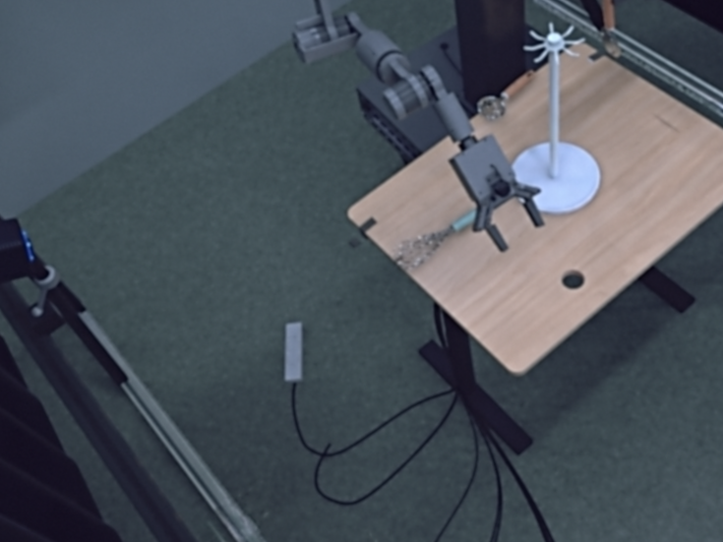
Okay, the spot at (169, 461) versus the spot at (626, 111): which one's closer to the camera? spot at (626, 111)
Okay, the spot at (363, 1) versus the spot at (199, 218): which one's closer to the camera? spot at (199, 218)
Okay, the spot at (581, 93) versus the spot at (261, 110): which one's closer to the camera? spot at (581, 93)
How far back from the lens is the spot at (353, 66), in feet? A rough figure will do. 10
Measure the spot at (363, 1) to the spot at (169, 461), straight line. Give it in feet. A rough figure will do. 7
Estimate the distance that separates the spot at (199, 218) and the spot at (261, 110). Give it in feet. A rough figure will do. 2
